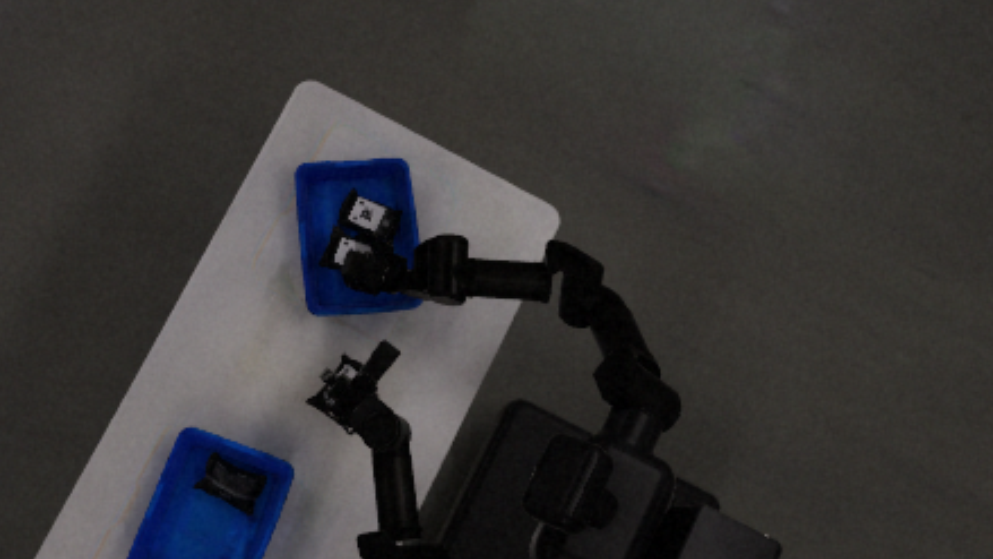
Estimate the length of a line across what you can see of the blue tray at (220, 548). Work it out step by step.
True span ≈ 24.1 cm
Edges: (152, 499), (267, 545)
Apparent span = √((267 − 152)² + (545 − 499)²) = 124 px
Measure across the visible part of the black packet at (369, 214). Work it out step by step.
True span ≈ 12.8 cm
Edges: (341, 205), (399, 225)
Apparent span = √((399 − 341)² + (225 − 205)²) = 61 px
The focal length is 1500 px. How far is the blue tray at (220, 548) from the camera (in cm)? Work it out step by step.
Depth = focal length × true span / apparent span = 1500 × 24.1 / 124 = 291.5 cm
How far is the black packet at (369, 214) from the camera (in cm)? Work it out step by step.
Depth = focal length × true span / apparent span = 1500 × 12.8 / 61 = 314.8 cm
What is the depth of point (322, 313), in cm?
305.4
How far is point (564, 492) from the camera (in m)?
2.44
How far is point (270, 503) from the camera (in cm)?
303.0
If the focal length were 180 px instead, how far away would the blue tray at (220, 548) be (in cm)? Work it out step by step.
Depth = focal length × true span / apparent span = 180 × 24.1 / 124 = 35.0 cm
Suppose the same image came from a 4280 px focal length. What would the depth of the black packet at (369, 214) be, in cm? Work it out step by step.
Depth = focal length × true span / apparent span = 4280 × 12.8 / 61 = 898.1 cm
